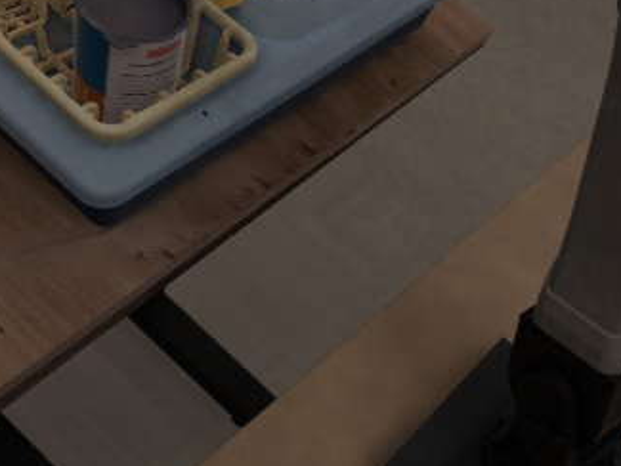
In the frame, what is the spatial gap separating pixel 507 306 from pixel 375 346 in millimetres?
113

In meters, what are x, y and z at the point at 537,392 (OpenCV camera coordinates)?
(0.118, 0.083, 0.471)

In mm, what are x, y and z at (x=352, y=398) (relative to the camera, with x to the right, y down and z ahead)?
(27, 107, 600)

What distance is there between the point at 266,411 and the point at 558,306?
21.4 centimetres

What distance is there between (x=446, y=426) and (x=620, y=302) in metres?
0.19

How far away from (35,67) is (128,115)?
0.06 meters

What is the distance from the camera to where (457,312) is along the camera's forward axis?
2.165 ft

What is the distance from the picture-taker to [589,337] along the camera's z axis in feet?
1.43

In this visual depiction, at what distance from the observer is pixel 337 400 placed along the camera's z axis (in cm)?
59.6

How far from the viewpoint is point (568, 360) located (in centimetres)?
45.2

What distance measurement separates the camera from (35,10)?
0.61 metres

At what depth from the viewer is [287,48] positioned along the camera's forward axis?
60.7 centimetres

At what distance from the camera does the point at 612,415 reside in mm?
452

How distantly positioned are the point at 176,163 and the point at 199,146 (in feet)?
0.06

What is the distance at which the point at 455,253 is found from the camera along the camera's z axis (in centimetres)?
69.1

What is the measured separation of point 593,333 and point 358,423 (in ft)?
0.67

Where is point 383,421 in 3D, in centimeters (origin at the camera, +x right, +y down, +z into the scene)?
(4.7, 12.2, 59.5)

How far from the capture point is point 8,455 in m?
1.14
